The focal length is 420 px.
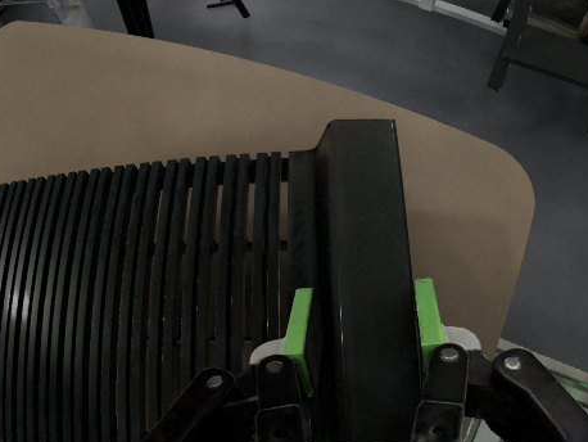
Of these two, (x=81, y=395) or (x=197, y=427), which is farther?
(x=81, y=395)

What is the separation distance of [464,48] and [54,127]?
156.4 centimetres

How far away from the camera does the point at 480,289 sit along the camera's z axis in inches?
8.76

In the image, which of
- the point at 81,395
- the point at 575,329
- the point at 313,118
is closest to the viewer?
the point at 81,395

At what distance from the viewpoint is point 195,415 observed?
0.349 ft

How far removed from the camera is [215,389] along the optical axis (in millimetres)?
114

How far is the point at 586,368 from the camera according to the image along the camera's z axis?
955mm

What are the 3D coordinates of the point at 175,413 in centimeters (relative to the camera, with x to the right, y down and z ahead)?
(-3.6, 5.4, 10.8)

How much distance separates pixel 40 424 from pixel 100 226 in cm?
10.4

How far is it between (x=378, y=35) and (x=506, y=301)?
1.522m

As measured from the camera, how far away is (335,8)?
1594 millimetres

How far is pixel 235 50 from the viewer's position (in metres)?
1.532

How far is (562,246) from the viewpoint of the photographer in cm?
111.2

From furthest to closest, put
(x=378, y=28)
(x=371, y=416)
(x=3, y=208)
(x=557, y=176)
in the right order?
(x=378, y=28)
(x=557, y=176)
(x=3, y=208)
(x=371, y=416)

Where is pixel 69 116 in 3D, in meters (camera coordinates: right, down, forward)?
(-0.188, -0.089, 0.307)

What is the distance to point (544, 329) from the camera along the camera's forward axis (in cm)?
101.9

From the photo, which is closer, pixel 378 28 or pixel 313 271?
pixel 313 271

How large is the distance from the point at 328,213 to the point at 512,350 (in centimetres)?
9.0

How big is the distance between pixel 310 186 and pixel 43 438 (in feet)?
0.588

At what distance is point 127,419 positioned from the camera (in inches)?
6.29

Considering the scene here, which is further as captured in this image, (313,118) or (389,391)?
(313,118)

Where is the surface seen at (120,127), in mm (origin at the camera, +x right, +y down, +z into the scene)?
(-133, -72, 294)

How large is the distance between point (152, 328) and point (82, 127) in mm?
205
